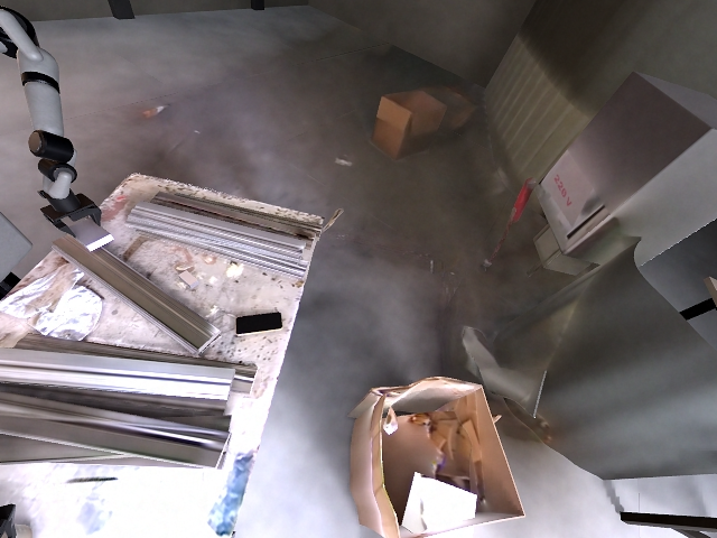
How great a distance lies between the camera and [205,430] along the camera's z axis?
2.218ft

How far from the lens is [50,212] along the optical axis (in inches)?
30.65

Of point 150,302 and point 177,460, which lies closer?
point 177,460

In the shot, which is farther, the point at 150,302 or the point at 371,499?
the point at 371,499

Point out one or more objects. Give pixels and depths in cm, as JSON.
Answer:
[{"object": "cardboard box", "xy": [449, 425], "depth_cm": 130.4}, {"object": "long grey moulding", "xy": [120, 380], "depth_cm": 71.2}, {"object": "wide dark brown moulding", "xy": [177, 317], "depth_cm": 82.1}, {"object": "grey block", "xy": [86, 228], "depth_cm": 87.3}, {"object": "long grey strips", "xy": [138, 434], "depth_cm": 64.2}]

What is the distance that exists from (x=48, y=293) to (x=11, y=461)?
44.3 cm

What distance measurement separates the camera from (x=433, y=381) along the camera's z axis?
1.177 m

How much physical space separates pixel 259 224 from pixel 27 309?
67.7 centimetres

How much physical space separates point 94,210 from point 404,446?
1.380 m

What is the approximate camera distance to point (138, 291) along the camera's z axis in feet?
2.754

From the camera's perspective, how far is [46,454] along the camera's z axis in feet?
1.966

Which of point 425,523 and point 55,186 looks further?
point 425,523

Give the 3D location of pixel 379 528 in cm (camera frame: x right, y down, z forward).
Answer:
(7.4, 92.9, 103.5)

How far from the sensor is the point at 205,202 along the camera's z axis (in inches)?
45.01

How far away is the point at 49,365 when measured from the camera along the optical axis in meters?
0.699

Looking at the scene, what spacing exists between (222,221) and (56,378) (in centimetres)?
60.8

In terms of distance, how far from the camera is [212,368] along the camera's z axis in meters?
0.769

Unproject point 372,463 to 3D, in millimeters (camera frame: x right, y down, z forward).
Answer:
(51, 707, 1051)
